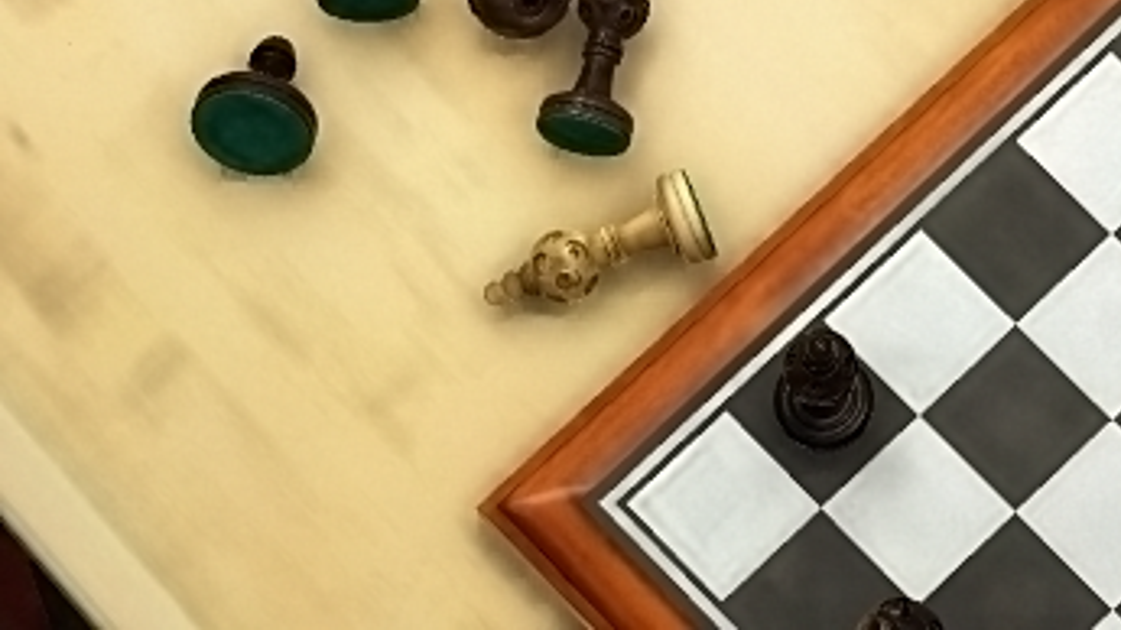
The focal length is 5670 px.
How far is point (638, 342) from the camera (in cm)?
168.1
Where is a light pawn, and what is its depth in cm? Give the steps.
Position in the image: (670, 212)
Edges: (484, 297), (701, 210)
Size in pixels = √((701 − 484)² + (297 − 210)²) = 234 px
Real size ≈ 7.0 cm
Distance from the camera = focal length × real size / size in pixels = 5670 × 7.0 / 234 = 169.6 cm
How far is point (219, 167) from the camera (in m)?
1.703
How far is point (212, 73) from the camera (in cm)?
171.4
